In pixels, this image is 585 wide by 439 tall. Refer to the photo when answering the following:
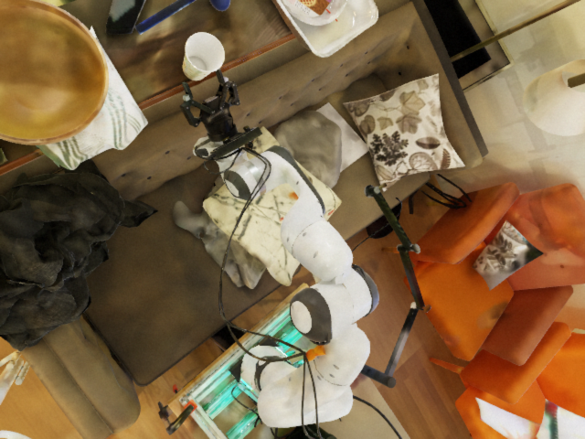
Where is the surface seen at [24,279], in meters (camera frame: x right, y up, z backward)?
(-0.703, -0.157, -1.148)

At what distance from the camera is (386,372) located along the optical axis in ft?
4.711

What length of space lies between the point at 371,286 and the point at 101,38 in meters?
0.830

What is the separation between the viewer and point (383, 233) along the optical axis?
8.292 ft

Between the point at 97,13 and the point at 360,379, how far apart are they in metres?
1.435

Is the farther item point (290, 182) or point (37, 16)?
point (290, 182)

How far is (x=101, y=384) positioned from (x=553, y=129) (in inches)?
71.20

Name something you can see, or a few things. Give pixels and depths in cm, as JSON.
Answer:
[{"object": "floral pillow", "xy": [417, 128], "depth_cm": 186.1}, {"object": "paper cup", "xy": [206, 51], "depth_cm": 105.2}, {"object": "dark rectangular block", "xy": [125, 12], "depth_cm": 98.7}]

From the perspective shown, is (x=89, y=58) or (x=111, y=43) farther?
(x=111, y=43)

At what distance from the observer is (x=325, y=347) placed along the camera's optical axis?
37.12 inches

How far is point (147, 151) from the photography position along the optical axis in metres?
1.377

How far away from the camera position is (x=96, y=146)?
97.8cm

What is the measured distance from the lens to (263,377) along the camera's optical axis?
1.257 meters

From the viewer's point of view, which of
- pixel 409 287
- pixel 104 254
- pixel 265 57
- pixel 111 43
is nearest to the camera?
pixel 111 43

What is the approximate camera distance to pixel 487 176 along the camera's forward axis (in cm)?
245.3

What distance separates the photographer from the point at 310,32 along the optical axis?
121.1cm

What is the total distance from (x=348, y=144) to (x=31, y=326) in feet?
4.514

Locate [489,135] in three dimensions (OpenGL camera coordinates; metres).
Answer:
(1.034, 0.439, -2.299)
